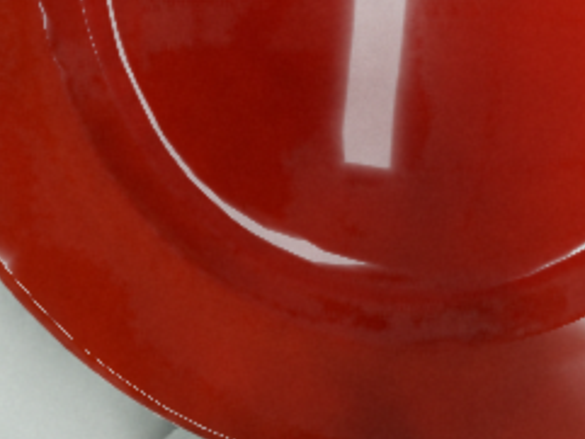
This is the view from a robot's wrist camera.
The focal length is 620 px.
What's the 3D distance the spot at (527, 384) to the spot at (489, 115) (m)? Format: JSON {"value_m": 0.069}
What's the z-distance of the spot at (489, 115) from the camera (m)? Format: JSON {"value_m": 0.168}
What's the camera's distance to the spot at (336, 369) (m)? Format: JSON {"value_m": 0.155}
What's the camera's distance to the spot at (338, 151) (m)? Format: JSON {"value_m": 0.163}
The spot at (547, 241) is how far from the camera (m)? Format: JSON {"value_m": 0.176}
